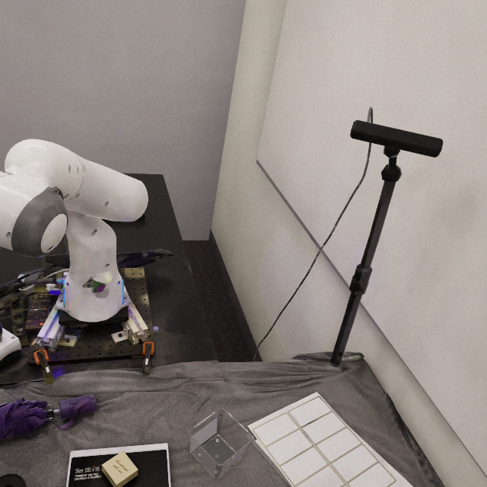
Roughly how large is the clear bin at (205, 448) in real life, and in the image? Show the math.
Physical size: about 11.5 cm
Edge pixels: (197, 461), (239, 423)
Apparent size = sqrt((239 - 197)^2 + (461 - 423)^2) = 57 px
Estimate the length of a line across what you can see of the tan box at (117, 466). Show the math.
Physical size: about 5.6 cm
Edge pixels: (111, 458), (128, 482)
Apparent size = sqrt((128 - 111)^2 + (482 - 458)^2) = 29 px
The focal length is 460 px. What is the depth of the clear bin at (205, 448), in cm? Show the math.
Distance = focal length * physical size / apparent size = 460 * 11.5 / 57 = 92.8 cm
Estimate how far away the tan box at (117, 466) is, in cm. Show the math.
Distance = focal length * physical size / apparent size = 460 * 5.6 / 29 = 88.8 cm
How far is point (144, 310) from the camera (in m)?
1.311
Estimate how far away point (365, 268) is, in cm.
108.0
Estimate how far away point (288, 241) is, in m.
1.819
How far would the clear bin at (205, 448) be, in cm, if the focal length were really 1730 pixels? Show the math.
Distance = focal length * physical size / apparent size = 1730 * 11.5 / 57 = 349.0 cm
